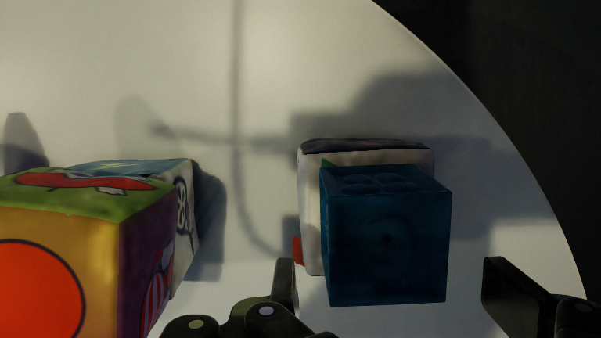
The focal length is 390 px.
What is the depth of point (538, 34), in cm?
99.3
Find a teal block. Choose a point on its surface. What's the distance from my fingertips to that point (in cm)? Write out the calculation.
Where the fingertips would meet: pixel (383, 268), depth ≈ 16.5 cm
Teal block: pixel (410, 212), depth ≈ 17.5 cm
Forward = object depth - fingertip depth = 17.5 - 16.5 = 1.0 cm
Right of the fingertips ≈ 1.4 cm
Down from the fingertips ≈ -2.2 cm
Distance = sqrt(forward^2 + right^2 + down^2) = sqrt(1.0^2 + 1.4^2 + (-2.2)^2) = 2.8 cm
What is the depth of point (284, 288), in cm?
12.6
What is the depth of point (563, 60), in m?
1.005
